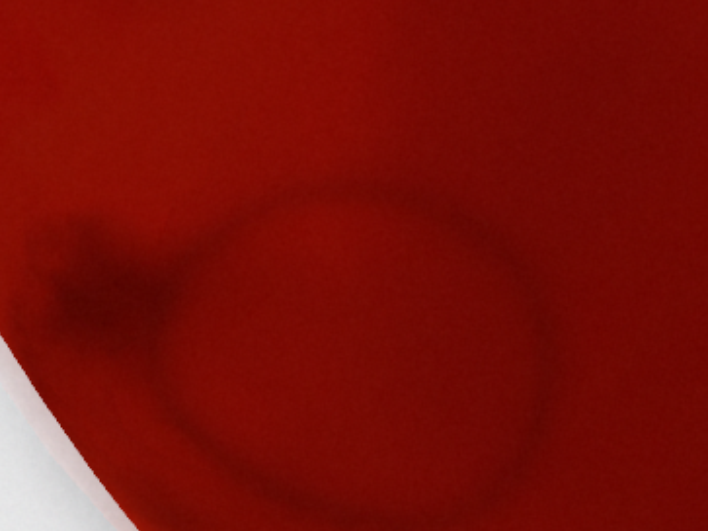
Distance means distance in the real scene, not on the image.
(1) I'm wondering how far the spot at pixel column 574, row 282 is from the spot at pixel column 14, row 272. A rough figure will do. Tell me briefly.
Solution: About 2 inches, straight-line.
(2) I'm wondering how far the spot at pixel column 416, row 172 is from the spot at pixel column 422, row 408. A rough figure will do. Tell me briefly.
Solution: About 1 inch, straight-line.
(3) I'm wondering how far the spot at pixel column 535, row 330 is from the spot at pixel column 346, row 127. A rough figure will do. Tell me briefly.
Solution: About 1 inch, straight-line.
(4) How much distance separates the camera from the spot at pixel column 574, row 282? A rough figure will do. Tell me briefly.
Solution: 2 inches.
